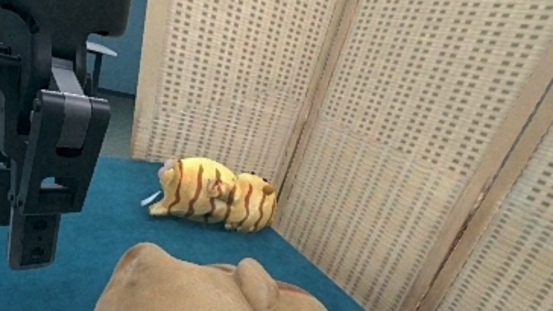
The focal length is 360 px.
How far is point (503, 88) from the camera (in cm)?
67.1
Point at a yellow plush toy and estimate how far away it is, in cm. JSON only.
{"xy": [198, 187], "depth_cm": 57.7}
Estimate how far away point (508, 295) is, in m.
0.65
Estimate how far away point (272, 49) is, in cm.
92.3
